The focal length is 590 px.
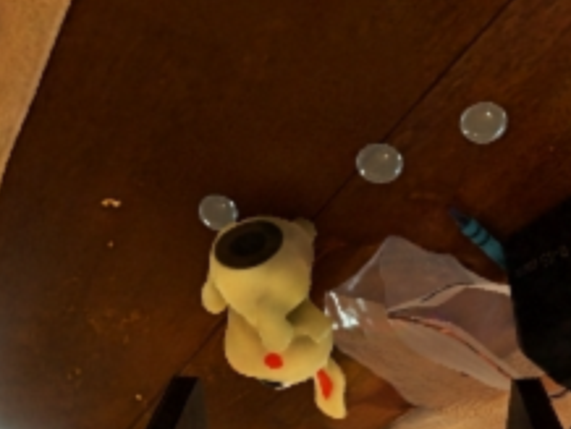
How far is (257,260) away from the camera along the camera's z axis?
9.93 inches

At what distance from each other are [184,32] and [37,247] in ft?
0.575

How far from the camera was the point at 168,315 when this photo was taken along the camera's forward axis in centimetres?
35.6

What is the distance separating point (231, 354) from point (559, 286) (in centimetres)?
16.0

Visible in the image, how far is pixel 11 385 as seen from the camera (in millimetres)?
464

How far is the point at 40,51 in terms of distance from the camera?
24.5 centimetres

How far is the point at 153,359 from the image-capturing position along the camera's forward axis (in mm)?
393

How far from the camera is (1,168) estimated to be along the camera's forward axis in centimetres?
29.6

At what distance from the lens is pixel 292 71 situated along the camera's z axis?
0.782ft

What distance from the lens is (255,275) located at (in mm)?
252

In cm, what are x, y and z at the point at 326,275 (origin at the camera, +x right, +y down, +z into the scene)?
(2.1, 3.3, 31.3)

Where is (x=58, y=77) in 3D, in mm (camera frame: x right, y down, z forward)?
(-106, -62, 257)
